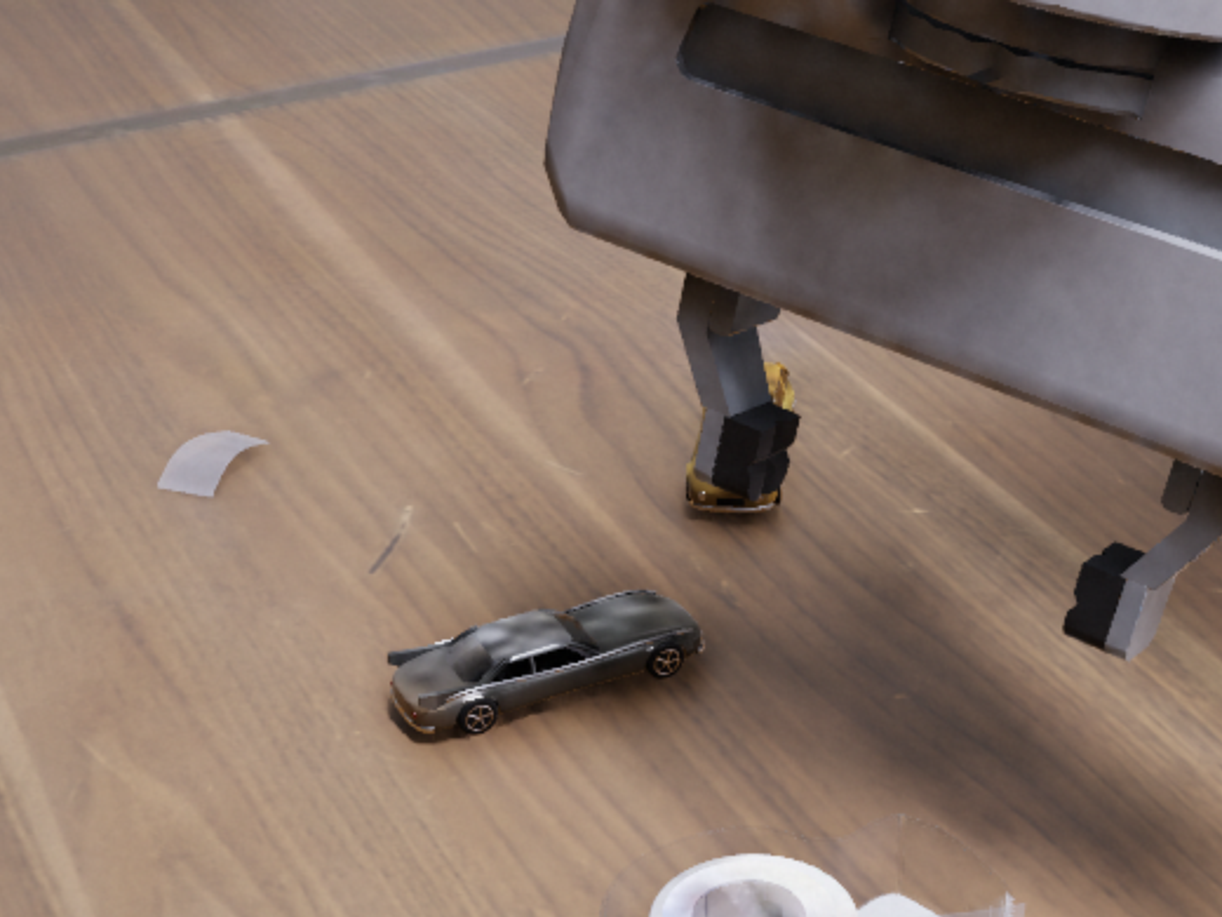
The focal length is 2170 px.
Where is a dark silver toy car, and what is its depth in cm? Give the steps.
Position in the image: (553, 659)
Edge pixels: (394, 705), (690, 616)
Size in pixels = sqrt((690 - 394)**2 + (705 - 616)**2) = 309 px
Real size ~ 8.0 cm
Distance = focal length * real size / size in pixels = 2170 * 8.0 / 309 = 56.2 cm
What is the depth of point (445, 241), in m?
0.787
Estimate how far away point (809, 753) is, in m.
0.522
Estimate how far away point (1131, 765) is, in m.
0.513
